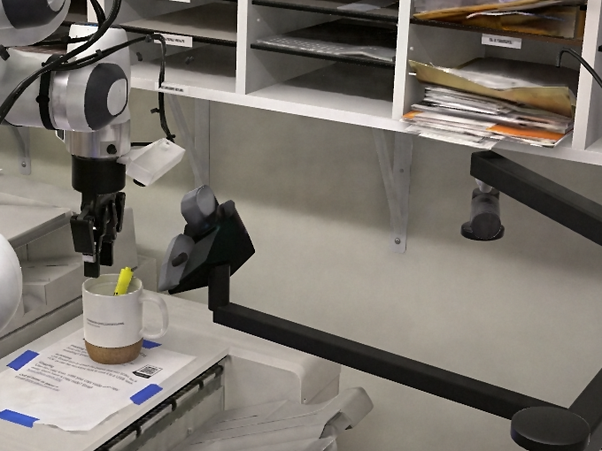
Which is the more faraway one, the white mug at (x=119, y=336) or the envelope at (x=542, y=26)?
Answer:
the white mug
Compute the depth of the white paper at (x=40, y=401) in camera coordinates. (Unit: feet) Round it. Spell it out.
Answer:
six feet
Looking at this photo, what's the depth of the point at (x=2, y=403) in feet? Round it. Spell it out.
Answer:
six feet
